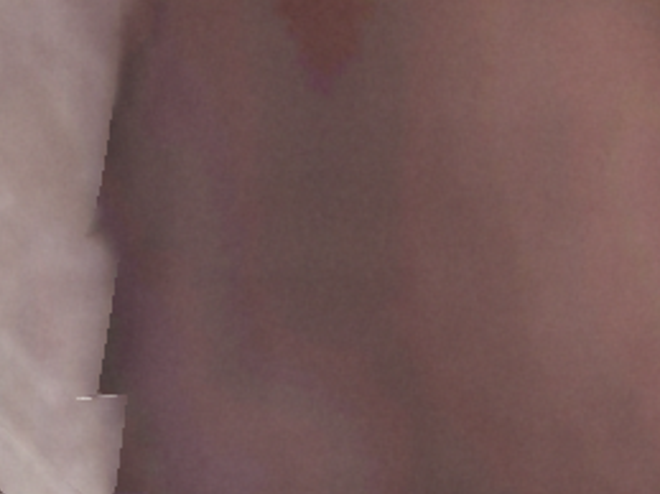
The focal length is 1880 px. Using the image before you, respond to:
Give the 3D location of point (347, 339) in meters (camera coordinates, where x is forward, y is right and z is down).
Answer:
(0.109, 0.001, 0.005)

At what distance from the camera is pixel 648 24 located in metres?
0.118

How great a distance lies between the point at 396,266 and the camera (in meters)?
0.111

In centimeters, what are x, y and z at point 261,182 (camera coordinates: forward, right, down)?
(11.4, -0.4, -0.4)

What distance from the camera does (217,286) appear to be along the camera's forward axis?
111mm

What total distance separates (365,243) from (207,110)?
14mm

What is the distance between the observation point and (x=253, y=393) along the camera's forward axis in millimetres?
108

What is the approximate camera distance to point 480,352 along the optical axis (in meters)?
0.108

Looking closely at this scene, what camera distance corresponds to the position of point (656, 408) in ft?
0.348

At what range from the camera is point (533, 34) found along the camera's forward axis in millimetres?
118

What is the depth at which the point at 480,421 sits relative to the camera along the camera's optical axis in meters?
0.106

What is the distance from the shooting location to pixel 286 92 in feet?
0.384

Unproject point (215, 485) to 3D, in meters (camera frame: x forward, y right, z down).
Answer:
(0.105, -0.006, 0.013)
